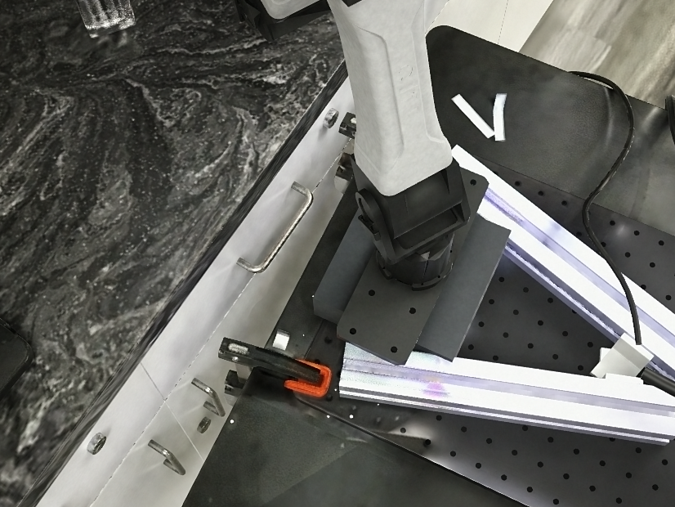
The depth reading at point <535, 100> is 44.4 inches.
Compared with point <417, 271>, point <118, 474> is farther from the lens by 6.3 inches.
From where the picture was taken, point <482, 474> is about 38.4 inches away.
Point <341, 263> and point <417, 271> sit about 3.7 inches from each other.
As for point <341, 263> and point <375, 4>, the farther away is point <341, 263>.
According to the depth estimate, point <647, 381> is 36.3 inches from the camera.
